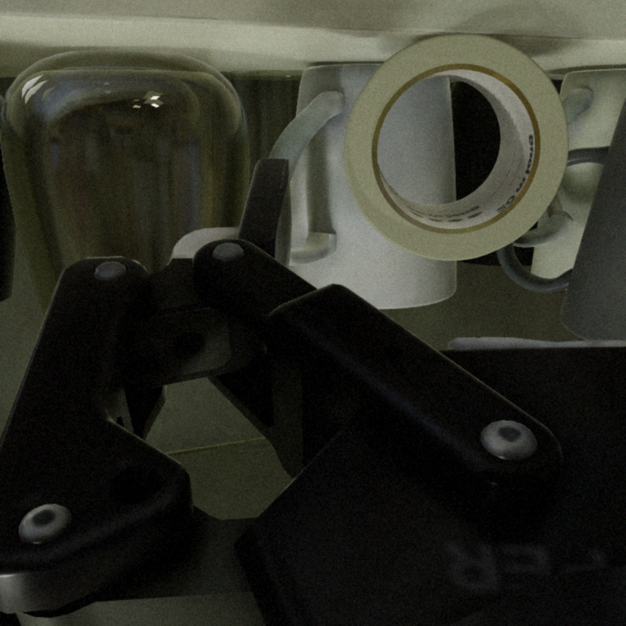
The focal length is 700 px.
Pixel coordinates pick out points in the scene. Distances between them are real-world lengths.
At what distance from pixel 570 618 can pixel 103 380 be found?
2.55 inches

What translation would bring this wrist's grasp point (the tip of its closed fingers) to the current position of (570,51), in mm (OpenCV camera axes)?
(47, -54, 65)

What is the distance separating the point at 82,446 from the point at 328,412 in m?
0.04

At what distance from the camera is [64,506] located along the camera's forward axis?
0.08 metres

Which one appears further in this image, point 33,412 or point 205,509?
point 205,509

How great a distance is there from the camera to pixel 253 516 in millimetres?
444

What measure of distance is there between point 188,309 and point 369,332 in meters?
0.04

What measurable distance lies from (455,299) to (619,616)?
536mm

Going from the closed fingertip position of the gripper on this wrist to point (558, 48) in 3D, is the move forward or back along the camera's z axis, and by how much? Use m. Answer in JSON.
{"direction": "forward", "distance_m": 0.053}

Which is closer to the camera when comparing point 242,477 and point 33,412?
point 33,412

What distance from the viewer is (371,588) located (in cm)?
7.0

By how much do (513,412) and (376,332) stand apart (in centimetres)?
2.0

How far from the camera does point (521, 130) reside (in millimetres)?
192

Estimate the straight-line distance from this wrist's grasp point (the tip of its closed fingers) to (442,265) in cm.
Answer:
13.9

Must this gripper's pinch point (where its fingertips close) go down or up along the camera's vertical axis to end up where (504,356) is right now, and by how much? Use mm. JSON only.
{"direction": "down", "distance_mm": 39}

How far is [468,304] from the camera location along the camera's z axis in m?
0.58

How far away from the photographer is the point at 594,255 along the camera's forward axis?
0.842ft

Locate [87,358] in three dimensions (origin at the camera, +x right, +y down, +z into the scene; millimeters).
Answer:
(-30, 6, 95)

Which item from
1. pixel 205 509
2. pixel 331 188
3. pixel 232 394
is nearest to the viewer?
pixel 232 394

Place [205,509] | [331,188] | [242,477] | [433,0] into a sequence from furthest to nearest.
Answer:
[242,477] > [205,509] > [331,188] > [433,0]

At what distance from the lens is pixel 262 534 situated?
0.251 ft

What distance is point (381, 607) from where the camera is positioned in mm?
68

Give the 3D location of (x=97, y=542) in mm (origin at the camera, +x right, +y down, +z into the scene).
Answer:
(-22, 23, 72)

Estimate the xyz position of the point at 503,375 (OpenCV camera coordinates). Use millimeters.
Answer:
(26, 8, 95)

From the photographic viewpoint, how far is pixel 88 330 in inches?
3.92

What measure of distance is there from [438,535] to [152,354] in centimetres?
5.9

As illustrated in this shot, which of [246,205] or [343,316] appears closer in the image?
[343,316]
